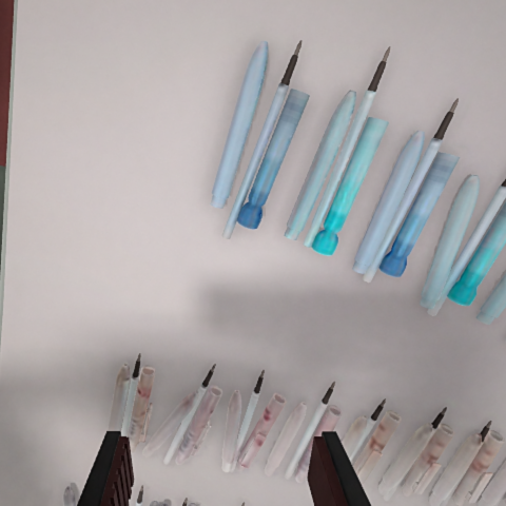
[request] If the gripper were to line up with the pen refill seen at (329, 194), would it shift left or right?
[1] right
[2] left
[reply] 1
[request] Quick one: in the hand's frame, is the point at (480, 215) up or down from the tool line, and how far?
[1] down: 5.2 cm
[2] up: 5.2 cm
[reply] 2
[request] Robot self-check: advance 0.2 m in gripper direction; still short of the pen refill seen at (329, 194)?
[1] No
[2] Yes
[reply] 1
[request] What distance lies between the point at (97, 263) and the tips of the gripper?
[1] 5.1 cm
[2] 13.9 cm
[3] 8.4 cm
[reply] 2
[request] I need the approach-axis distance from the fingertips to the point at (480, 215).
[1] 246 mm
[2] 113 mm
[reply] 2
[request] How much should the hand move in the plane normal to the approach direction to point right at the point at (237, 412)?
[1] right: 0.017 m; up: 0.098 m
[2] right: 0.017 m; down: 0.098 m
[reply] 2
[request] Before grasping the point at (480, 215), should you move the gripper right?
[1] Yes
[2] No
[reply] 1
